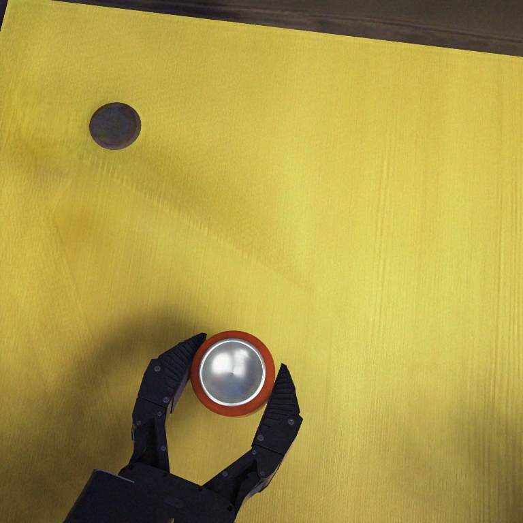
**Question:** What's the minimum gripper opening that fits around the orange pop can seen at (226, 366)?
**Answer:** 0.07m

